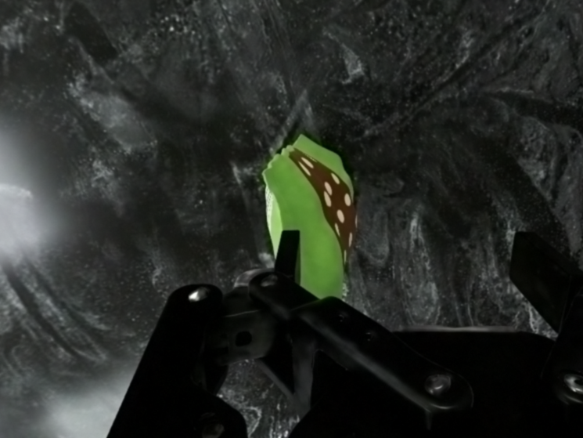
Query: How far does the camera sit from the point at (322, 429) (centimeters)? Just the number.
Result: 7.5
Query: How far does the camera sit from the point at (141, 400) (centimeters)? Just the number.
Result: 8.1
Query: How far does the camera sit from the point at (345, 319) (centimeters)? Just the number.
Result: 9.5
